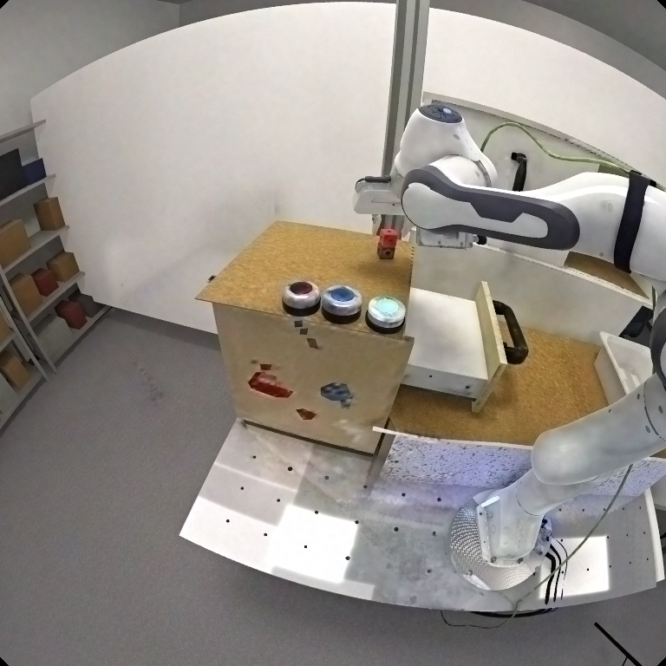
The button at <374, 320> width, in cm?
6.6 centimetres
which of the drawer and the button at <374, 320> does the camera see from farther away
The drawer
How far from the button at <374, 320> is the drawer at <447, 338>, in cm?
25.6 centimetres
